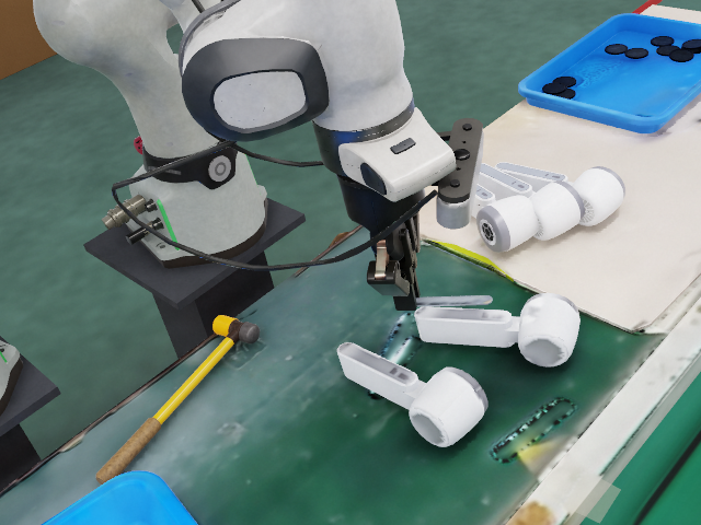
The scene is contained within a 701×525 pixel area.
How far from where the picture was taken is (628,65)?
1311 millimetres

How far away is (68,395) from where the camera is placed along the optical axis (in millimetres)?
2021

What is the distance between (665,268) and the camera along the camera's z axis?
0.917 metres

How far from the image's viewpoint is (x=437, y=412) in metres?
0.738

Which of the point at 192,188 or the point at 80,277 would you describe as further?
the point at 80,277

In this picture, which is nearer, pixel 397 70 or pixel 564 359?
pixel 397 70

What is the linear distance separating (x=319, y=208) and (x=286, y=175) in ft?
0.838

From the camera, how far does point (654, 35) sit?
1.379 metres

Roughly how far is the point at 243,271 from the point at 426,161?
0.560 m

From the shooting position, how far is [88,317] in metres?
2.260

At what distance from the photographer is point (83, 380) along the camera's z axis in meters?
2.057

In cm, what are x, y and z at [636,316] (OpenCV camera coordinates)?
(30.7, 5.8, 86.4)

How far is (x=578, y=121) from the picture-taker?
120.0 cm

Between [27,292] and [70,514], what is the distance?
1.830m

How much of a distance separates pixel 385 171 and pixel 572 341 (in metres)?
0.302

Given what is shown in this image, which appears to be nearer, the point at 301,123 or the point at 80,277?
the point at 301,123

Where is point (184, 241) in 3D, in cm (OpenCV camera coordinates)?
(-21.7, -2.8, 104.5)
